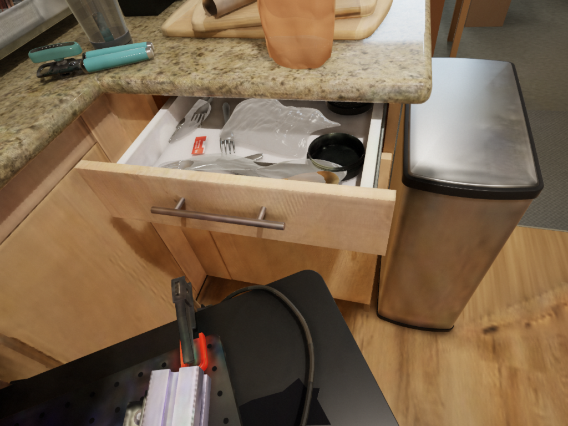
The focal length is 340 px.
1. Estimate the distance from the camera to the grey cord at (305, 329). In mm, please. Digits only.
359
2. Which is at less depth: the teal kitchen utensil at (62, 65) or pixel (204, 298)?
teal kitchen utensil at (62, 65)
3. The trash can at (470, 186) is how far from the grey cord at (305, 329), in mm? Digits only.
439
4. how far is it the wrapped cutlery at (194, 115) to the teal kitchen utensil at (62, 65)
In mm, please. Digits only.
244
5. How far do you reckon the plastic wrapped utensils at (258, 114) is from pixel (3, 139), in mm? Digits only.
410
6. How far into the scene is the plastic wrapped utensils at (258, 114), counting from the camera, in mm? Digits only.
670
